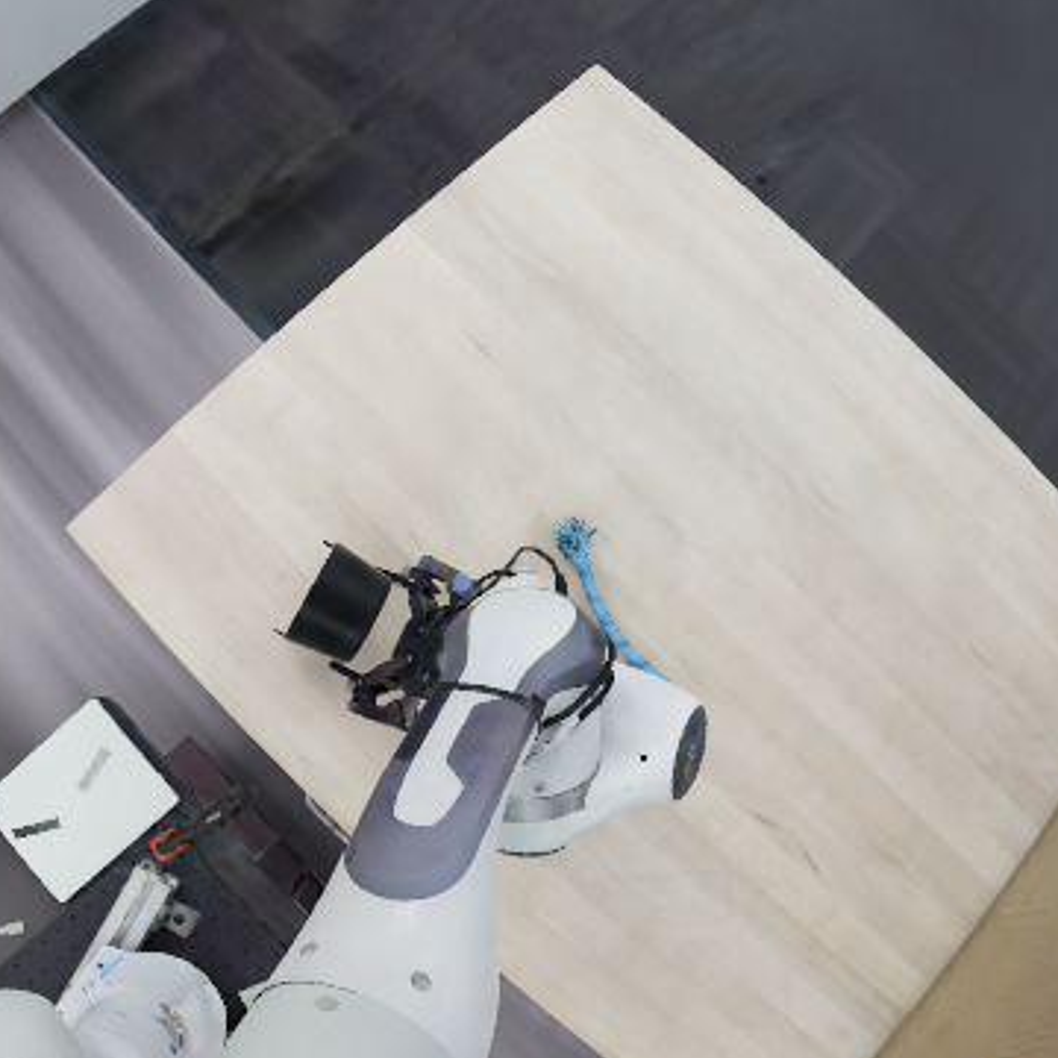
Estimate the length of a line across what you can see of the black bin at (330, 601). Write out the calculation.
Real size ≈ 8.7 cm
Edge pixels: (312, 649), (363, 558)
Apparent size = √((363 - 312)² + (649 - 558)²) = 104 px
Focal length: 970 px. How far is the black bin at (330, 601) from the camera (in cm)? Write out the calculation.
Depth = focal length · real size / apparent size = 970 · 8.7 / 104 = 81.1 cm
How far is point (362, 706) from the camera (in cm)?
77.7
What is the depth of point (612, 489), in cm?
98.0
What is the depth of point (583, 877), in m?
0.860
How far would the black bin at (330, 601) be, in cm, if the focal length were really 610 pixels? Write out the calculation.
Depth = focal length · real size / apparent size = 610 · 8.7 / 104 = 51.0 cm
